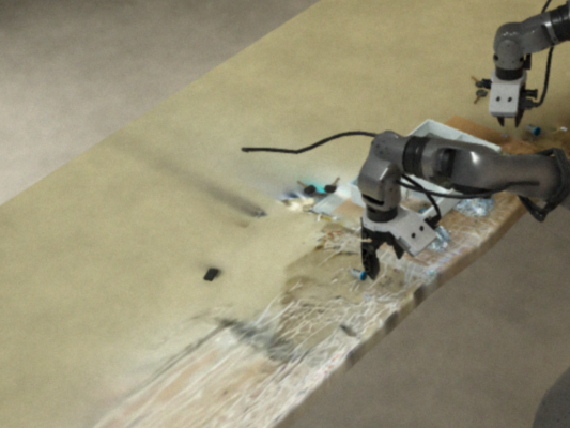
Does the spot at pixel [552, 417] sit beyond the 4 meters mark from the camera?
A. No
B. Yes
A.
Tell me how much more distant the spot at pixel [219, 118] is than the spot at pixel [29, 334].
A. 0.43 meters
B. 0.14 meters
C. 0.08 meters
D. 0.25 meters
A.
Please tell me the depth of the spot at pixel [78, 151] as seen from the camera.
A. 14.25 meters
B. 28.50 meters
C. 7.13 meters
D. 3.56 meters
D.
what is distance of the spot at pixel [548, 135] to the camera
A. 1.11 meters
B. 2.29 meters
B.
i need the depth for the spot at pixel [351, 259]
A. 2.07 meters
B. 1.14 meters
A.
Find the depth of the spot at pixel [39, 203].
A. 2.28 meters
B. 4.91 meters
A.
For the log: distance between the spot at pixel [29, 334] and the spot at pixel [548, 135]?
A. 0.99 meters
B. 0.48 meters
A.
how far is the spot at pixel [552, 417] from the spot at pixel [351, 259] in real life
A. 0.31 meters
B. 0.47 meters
B.
